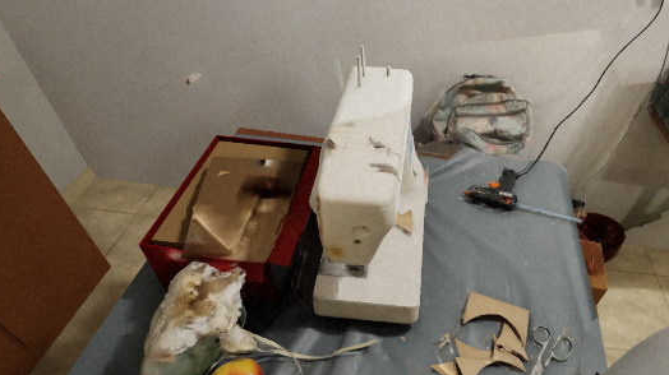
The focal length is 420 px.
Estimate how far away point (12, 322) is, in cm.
135.1
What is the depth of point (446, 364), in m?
0.646
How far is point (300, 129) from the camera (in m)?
1.796
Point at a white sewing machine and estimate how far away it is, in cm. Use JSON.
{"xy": [384, 287], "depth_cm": 66.0}
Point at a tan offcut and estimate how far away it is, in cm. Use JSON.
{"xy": [473, 366], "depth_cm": 63.6}
